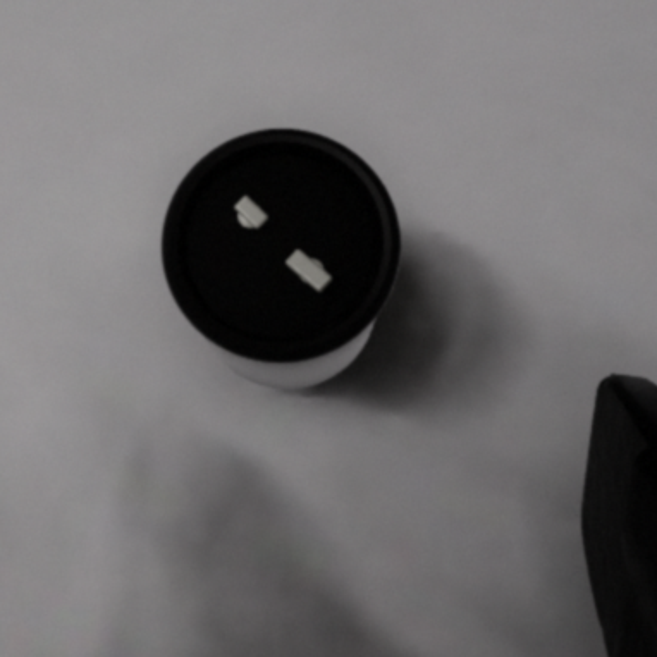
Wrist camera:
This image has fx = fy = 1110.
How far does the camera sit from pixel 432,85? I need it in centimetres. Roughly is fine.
approximately 18 cm
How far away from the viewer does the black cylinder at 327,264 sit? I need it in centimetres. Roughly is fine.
approximately 13 cm
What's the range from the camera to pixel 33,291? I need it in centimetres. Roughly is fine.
approximately 17 cm
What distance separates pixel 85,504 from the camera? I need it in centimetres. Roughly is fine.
approximately 17 cm
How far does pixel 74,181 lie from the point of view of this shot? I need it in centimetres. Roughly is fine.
approximately 18 cm
